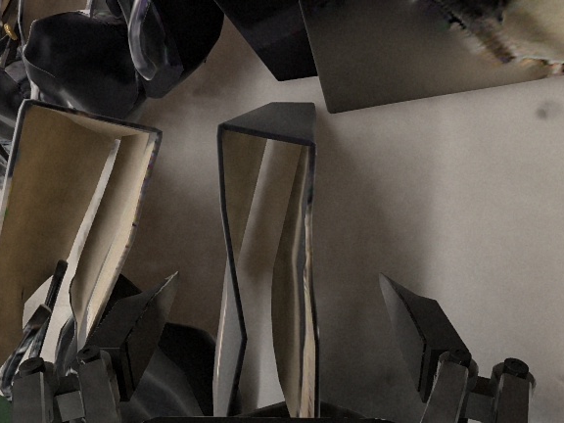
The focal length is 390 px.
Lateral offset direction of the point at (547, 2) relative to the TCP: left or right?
Looks like right.
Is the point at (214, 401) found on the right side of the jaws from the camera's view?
nope
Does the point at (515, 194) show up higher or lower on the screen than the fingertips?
In the shot, the point at (515, 194) appears higher than the fingertips.
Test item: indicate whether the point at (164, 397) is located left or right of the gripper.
Left, I think.
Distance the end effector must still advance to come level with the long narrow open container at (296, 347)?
Looks like 0.7 cm.
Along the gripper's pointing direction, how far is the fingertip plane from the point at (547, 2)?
Roughly 11.0 cm ahead of the tips.
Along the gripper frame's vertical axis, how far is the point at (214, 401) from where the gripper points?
Move 8.3 cm down.
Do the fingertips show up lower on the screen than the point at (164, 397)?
Nope.
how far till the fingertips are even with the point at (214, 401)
0.7 cm in the pointing direction.
